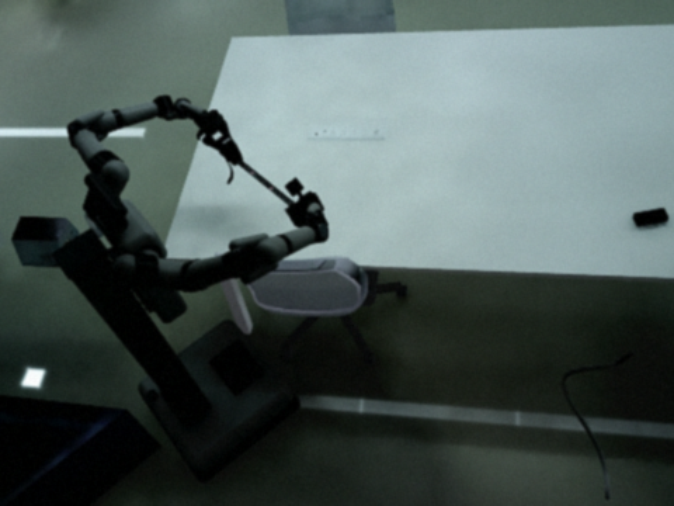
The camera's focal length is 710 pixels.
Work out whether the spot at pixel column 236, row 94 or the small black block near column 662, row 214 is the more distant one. the spot at pixel column 236, row 94
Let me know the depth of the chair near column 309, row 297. 2.50 metres
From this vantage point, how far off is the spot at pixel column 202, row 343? 2.89 metres
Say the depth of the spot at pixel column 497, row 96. 2.73 metres
